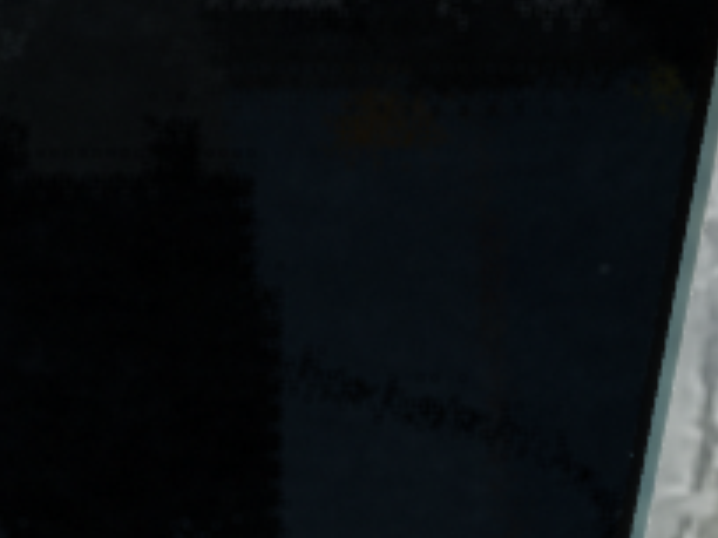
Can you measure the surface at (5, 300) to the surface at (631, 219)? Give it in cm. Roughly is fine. 3 cm
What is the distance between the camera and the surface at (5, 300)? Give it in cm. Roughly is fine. 13 cm
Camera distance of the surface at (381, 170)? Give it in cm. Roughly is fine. 12 cm
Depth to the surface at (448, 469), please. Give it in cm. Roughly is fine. 14 cm
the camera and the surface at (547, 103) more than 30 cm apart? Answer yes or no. no
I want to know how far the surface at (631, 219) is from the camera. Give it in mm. 127 mm
